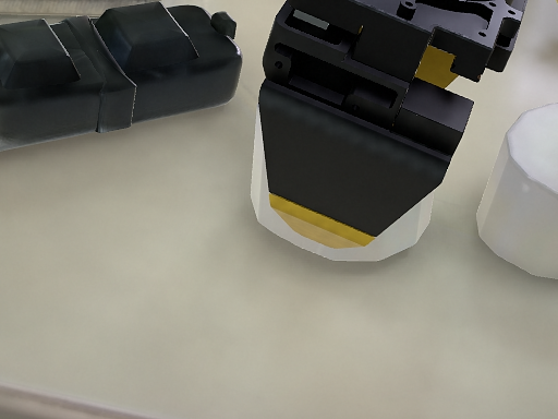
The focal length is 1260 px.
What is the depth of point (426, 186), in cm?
37.0
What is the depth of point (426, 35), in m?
0.351
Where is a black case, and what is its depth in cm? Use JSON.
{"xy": [40, 76], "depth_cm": 46.7}
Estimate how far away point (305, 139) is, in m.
0.374
